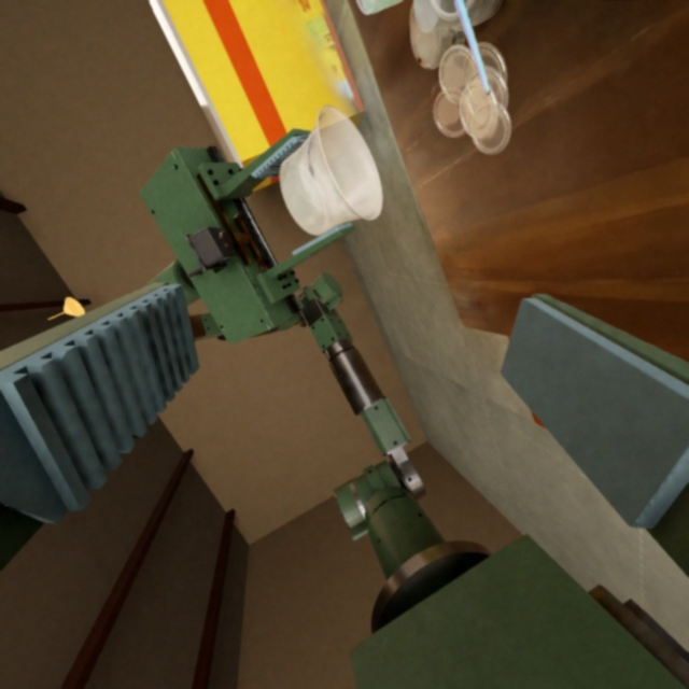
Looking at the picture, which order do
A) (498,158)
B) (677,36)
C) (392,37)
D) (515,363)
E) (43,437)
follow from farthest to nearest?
(392,37), (498,158), (677,36), (515,363), (43,437)

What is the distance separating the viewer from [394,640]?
0.273 meters

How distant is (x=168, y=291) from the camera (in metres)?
0.074

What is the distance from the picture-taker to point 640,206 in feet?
1.051

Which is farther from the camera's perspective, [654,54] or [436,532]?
[436,532]

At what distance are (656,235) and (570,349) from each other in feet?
1.297

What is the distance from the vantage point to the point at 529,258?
482mm

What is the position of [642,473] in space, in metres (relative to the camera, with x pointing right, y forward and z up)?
(0.044, 0.046, -0.019)

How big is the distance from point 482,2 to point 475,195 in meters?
0.233

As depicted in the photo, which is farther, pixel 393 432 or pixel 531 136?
pixel 393 432

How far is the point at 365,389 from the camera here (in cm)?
56.7

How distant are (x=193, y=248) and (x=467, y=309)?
2.049 ft

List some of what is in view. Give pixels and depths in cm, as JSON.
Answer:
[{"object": "clear plastic lid", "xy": [501, 136], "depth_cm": 42.2}, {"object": "small clear cup", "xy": [332, 199], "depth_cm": 19.0}, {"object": "spoon", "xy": [472, 41], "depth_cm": 28.8}]

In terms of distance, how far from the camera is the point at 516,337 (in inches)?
3.16

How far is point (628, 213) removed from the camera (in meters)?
0.333

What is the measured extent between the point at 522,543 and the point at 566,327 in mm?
332

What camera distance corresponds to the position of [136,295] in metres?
0.068

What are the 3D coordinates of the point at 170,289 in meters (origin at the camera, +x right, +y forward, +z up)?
(-0.041, 0.074, 0.013)
